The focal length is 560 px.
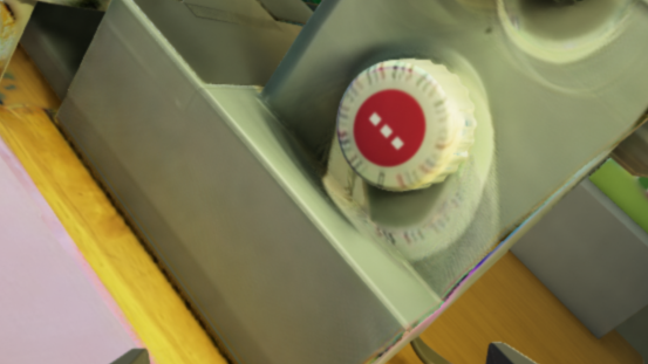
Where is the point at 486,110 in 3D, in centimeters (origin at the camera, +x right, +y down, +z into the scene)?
(6.5, -2.9, 22.2)

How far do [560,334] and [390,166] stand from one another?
0.36m

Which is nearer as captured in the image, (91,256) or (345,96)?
(345,96)

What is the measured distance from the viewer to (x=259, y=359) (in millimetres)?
254

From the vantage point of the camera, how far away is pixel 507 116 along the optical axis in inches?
8.60

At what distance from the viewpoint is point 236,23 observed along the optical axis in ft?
1.10

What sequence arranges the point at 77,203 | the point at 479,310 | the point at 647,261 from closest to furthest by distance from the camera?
the point at 77,203
the point at 479,310
the point at 647,261

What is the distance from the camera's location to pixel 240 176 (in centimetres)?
24.7

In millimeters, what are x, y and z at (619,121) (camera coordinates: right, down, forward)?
(106, -22, 200)

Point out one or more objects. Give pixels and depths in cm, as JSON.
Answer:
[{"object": "pink sheet", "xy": [47, 213], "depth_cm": 26.6}]

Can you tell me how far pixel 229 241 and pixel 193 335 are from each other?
5.1cm

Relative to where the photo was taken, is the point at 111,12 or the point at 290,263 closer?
the point at 290,263

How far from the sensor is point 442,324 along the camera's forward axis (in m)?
0.40

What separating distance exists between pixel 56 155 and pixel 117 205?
42mm

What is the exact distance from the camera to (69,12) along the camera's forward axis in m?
0.37

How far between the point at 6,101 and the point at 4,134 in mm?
28

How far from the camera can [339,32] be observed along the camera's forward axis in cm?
25.3

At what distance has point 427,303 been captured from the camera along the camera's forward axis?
235mm
